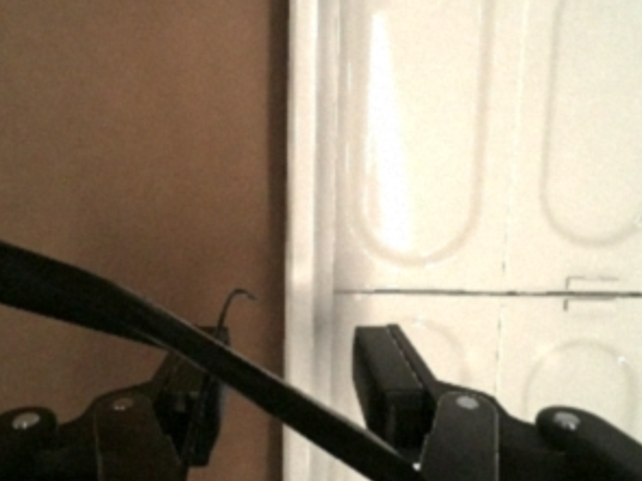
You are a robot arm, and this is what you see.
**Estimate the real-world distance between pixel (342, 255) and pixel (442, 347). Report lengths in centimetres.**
6.7 cm

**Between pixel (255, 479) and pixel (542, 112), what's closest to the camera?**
Pixel (542, 112)

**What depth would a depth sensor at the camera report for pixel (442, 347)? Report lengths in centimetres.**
22.7 cm

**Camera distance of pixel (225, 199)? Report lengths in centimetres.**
23.5 cm

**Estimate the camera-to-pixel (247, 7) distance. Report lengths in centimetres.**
21.9 cm

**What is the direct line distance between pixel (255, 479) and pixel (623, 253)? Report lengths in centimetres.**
22.6 cm

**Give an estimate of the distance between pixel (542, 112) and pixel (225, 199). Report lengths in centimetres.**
15.7 cm

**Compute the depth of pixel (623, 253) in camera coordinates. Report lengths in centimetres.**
22.4 cm

